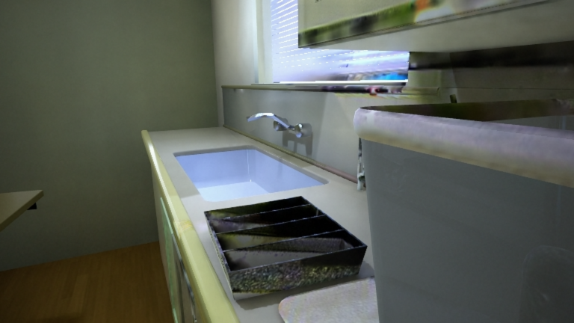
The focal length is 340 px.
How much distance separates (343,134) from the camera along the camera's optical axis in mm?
1080

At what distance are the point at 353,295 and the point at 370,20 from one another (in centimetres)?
36.1

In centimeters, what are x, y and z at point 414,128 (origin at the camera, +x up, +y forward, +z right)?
(1.8, 18.6, 6.9)

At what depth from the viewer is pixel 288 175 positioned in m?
1.348

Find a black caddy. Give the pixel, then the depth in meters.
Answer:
[298, 251], 0.565 meters

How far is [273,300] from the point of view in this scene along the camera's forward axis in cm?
48.4

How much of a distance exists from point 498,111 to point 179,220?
0.623 metres

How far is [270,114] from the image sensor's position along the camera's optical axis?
1308mm

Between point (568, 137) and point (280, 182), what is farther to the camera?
point (280, 182)

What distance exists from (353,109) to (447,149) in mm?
868

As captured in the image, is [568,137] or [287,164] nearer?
[568,137]

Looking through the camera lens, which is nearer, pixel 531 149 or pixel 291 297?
pixel 531 149

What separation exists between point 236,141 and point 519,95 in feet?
4.523

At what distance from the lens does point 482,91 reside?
643mm

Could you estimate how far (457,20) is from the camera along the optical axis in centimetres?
31.7

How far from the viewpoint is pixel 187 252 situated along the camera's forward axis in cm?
60.4

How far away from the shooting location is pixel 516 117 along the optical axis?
332 millimetres

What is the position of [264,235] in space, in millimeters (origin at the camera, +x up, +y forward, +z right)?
(-132, 609, -39)
